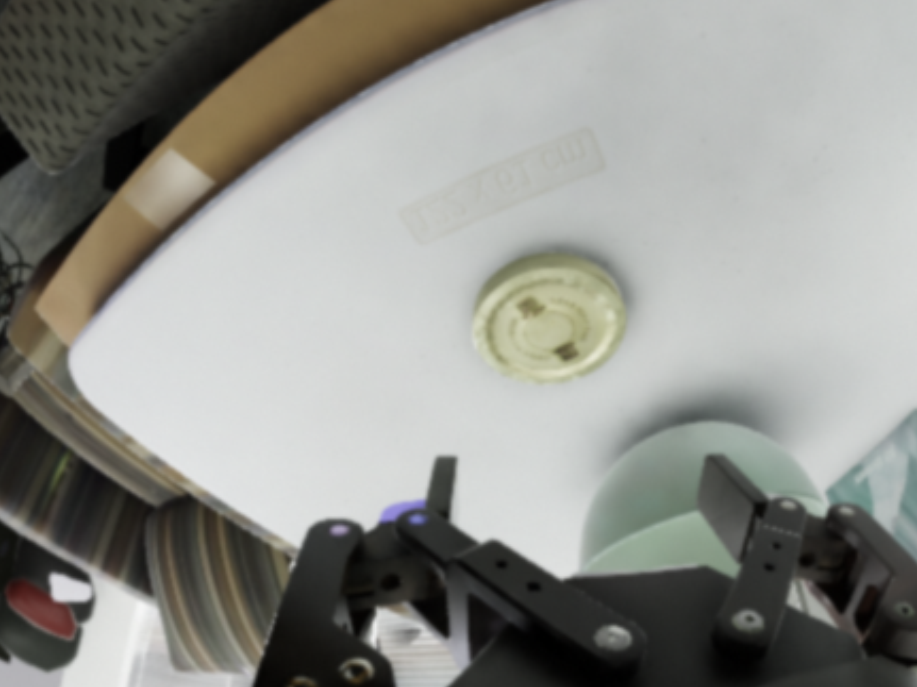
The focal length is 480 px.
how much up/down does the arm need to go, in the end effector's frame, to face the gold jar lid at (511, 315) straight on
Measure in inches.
1.9 inches up
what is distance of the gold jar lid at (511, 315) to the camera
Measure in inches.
7.6 inches
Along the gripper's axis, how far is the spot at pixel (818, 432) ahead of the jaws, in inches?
4.0 inches
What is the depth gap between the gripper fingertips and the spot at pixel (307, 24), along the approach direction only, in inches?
0.9 inches
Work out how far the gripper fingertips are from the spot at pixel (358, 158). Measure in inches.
5.4 inches
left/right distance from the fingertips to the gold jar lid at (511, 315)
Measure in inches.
0.9 inches to the left
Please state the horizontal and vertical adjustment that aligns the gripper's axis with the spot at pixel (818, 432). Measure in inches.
7.7 inches to the right, 1.2 inches down
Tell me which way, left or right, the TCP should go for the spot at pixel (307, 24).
Left
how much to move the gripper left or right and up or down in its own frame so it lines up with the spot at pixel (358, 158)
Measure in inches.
3.1 inches to the left, 4.4 inches up
